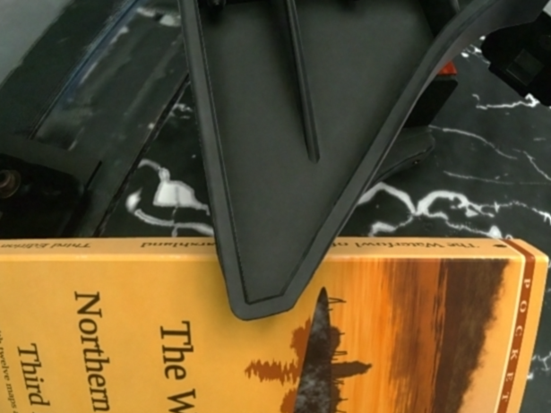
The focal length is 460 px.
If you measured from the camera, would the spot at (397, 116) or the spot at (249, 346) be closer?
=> spot at (397, 116)
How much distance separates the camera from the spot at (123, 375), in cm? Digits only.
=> 11.9
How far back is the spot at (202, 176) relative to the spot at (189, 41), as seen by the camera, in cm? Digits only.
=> 12.9
